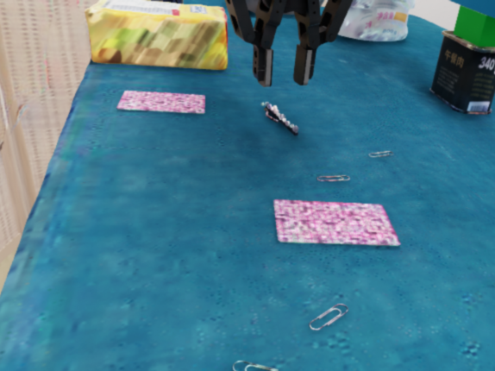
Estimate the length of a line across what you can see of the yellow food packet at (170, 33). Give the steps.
Actual span: about 17.0 cm
Opposite edges: (88, 29), (227, 37)
Apparent span = sqrt((227 - 88)^2 + (37 - 29)^2) = 139 px
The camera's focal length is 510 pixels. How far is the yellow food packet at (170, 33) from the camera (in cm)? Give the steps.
Depth = focal length * actual span / apparent span = 510 * 17.0 / 139 = 62.4 cm
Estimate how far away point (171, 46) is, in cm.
65.6
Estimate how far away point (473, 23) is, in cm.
62.2
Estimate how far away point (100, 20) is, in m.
0.626
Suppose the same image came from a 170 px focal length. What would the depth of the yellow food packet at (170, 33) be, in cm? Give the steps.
Depth = focal length * actual span / apparent span = 170 * 17.0 / 139 = 20.8 cm
